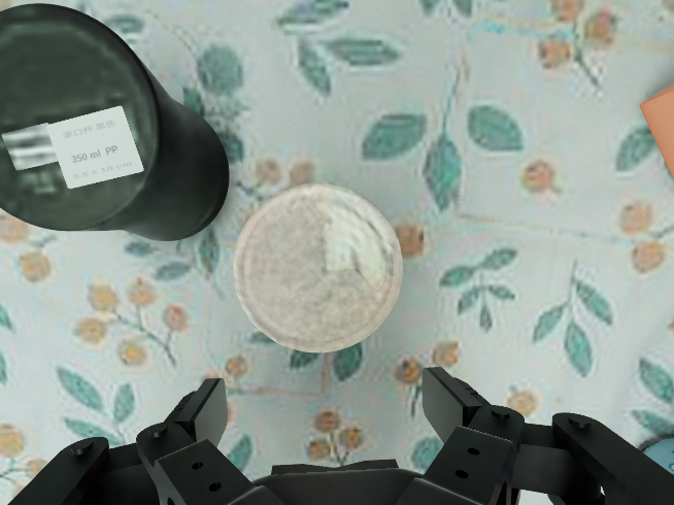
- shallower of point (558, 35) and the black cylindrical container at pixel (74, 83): black cylindrical container at pixel (74, 83)
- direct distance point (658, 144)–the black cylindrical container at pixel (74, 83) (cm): 33.5
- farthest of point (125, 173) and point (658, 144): point (658, 144)
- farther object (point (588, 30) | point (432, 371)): point (588, 30)
